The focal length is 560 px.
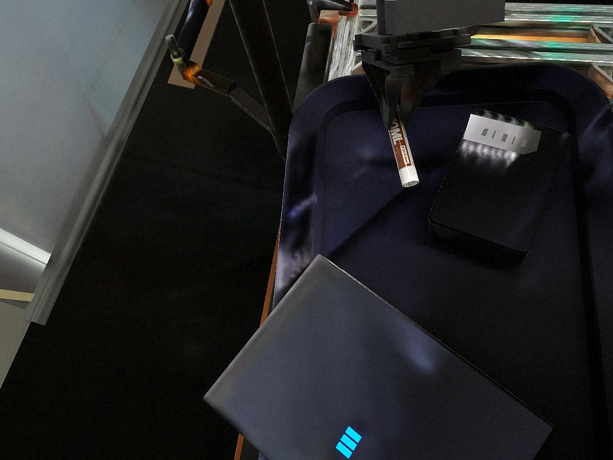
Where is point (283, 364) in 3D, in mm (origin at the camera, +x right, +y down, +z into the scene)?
(-26, 149, 621)

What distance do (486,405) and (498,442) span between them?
36 mm

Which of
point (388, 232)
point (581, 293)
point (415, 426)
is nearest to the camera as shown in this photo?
point (415, 426)

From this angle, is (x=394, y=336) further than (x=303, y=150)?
No

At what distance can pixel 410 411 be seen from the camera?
0.586 meters

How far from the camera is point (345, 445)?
0.584 m

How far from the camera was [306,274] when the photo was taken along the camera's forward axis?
65.2 cm

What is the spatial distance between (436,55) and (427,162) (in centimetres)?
23.7

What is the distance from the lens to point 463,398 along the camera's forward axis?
22.97 inches

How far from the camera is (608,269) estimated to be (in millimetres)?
603

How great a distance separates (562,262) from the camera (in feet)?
2.088

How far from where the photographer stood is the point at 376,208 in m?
0.709

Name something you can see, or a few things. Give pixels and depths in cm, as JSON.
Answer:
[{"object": "small black box", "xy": [513, 174], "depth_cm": 62.8}]

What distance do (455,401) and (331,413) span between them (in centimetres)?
13.1

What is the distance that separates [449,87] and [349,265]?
265 mm

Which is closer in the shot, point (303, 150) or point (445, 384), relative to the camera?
point (445, 384)

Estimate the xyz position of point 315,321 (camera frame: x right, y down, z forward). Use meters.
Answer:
(0.010, 0.103, 0.632)

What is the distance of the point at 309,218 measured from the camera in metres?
0.701
